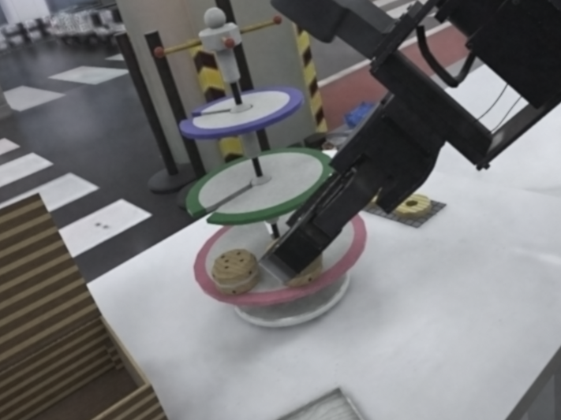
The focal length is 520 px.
What depth would a depth sensor at the camera report for the cooling rack at pixel (416, 221)? Looks like 0.745 metres.
What depth would a depth sensor at the camera report for the stand at pixel (218, 33)? Looks like 0.519 metres.
What depth would a depth sensor at the camera report for the round baked treat at pixel (233, 277)? Looks like 0.572 metres.
What depth would a depth sensor at the camera report for the surface at (188, 230)? Looks like 0.901 metres.
What depth would a depth sensor at the camera report for the round plate at pixel (267, 110)? Looks like 0.547 metres.
What depth would a depth sensor at the camera report for the surface at (309, 388)? Looks like 0.537 metres.
